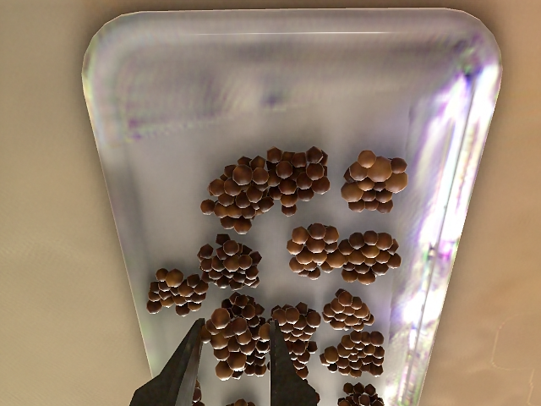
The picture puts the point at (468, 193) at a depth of 5.1 inches.
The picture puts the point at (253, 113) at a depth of 4.8 inches.
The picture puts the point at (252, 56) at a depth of 4.4 inches.
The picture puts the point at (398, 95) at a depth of 4.7 inches.
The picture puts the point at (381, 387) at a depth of 7.2 inches.
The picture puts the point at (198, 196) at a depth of 5.3 inches.
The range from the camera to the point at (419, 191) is 5.3 inches.
